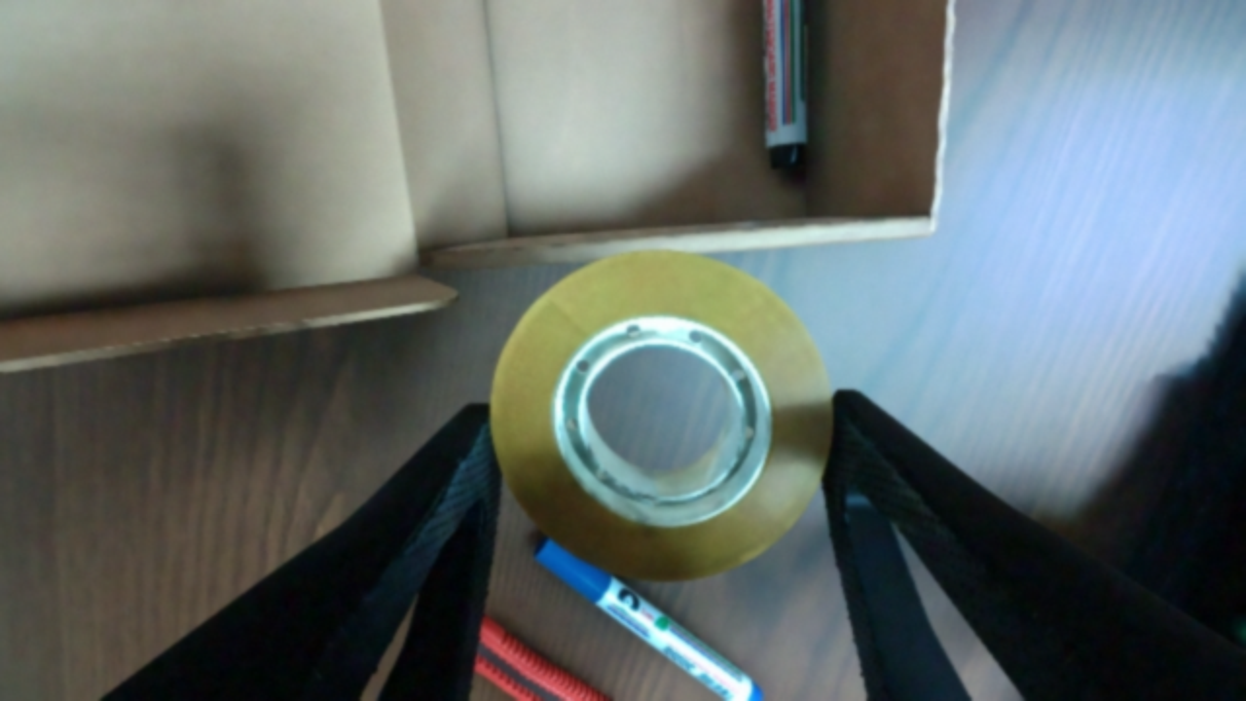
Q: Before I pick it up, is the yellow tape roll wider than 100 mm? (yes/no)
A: No
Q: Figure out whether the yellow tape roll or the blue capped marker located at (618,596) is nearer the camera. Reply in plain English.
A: Of the yellow tape roll and the blue capped marker located at (618,596), the one nearer the lens is the yellow tape roll.
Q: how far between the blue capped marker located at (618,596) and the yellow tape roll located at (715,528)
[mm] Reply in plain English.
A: From the blue capped marker located at (618,596) to the yellow tape roll located at (715,528) it is 200 mm.
